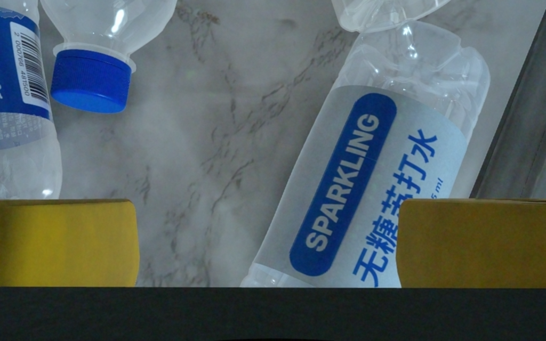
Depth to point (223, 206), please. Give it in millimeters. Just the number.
243

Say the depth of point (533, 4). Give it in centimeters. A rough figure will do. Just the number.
29

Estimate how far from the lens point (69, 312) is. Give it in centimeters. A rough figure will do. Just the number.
2

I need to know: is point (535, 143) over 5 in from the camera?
yes

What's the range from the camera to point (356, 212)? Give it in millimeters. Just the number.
188

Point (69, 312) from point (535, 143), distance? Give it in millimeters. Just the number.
310

